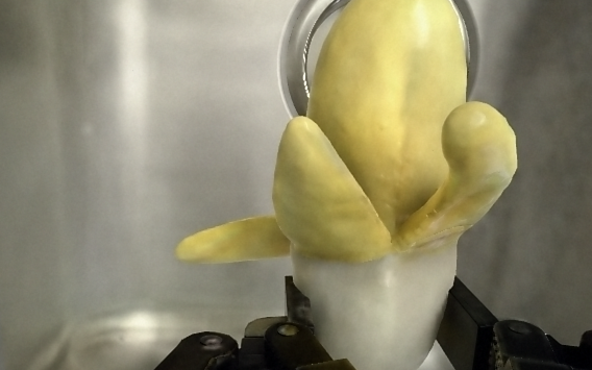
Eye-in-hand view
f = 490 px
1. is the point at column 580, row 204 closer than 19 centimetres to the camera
no
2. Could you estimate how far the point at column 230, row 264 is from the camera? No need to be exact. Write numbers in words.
thirty-two centimetres
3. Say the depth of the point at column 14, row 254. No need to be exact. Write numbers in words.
twenty centimetres
